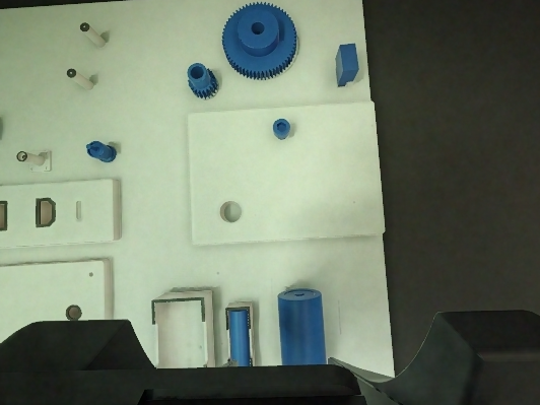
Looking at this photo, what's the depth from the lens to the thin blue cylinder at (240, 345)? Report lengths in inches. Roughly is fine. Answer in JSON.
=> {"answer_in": 7}
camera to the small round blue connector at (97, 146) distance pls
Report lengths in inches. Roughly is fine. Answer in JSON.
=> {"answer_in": 8}
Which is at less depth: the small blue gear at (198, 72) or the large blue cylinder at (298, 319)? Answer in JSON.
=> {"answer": "large blue cylinder"}
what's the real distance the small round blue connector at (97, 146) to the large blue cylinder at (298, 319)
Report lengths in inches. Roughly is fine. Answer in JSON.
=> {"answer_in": 8}
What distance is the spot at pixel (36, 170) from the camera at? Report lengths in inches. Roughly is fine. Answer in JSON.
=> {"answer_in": 9}
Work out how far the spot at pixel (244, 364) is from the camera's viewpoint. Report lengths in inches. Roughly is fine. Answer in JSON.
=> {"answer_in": 7}
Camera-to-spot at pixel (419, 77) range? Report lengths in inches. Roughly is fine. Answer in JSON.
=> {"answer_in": 9}
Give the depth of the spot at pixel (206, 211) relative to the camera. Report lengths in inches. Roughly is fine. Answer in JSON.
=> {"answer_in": 8}
